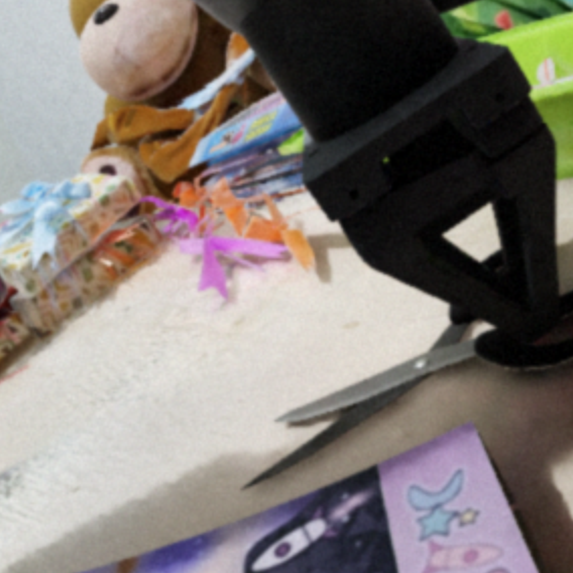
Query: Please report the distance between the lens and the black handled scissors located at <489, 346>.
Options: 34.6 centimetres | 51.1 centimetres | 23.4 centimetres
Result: 23.4 centimetres
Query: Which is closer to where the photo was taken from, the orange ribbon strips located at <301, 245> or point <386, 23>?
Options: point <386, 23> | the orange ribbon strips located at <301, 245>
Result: point <386, 23>
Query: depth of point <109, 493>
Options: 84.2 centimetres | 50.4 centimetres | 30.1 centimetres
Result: 30.1 centimetres
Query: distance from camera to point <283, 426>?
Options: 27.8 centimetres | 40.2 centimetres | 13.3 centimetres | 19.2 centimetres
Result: 27.8 centimetres
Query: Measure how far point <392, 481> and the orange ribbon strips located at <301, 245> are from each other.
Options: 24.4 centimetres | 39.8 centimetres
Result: 24.4 centimetres
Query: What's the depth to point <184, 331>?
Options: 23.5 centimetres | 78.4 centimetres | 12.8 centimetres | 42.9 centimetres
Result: 42.9 centimetres
